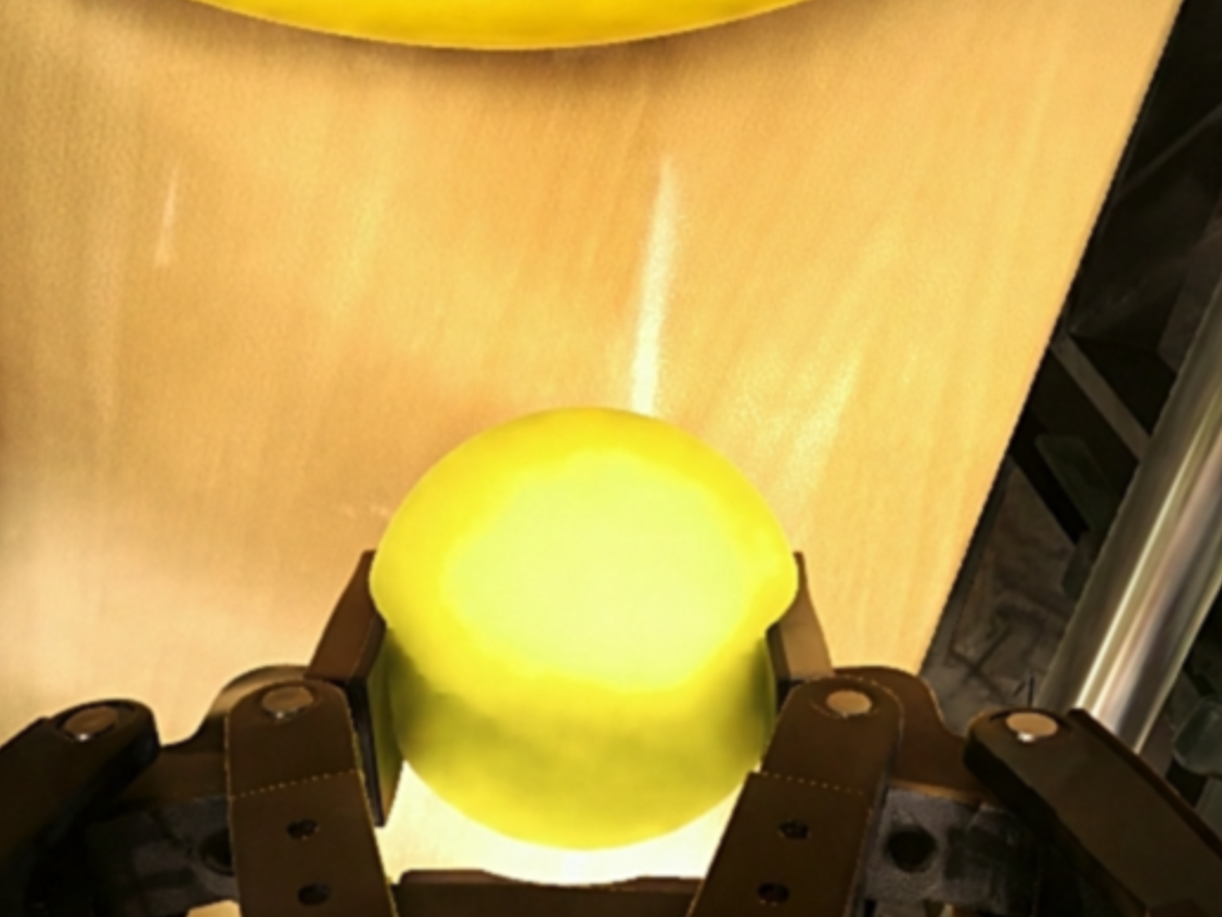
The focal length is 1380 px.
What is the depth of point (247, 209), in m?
0.232
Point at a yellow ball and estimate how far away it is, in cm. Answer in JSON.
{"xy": [586, 572], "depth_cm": 16.0}
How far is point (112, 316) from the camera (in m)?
0.240
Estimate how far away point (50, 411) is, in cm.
24.7
